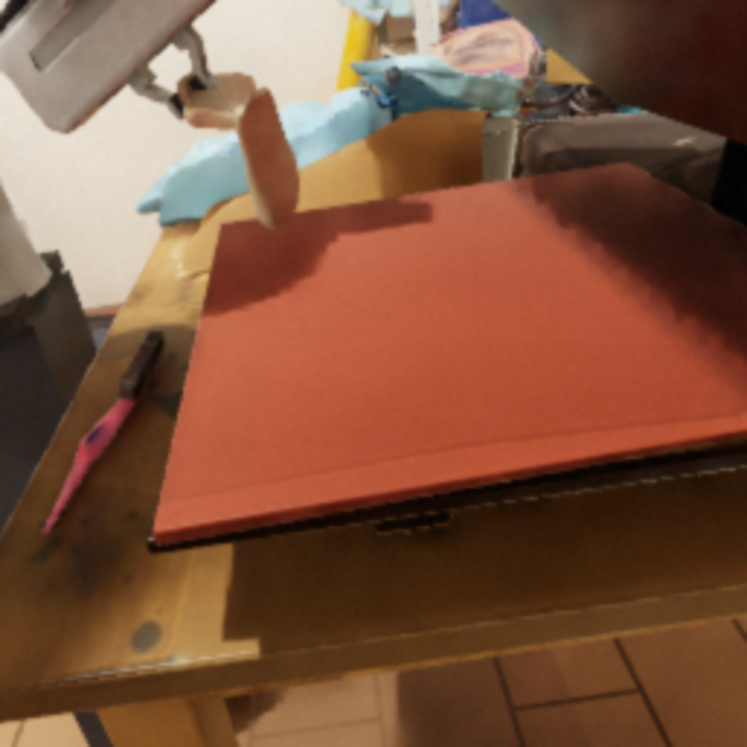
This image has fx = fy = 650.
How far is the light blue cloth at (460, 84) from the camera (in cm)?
83.5
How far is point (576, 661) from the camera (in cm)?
100.4
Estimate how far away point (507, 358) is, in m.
0.327
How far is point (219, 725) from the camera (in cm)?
41.0
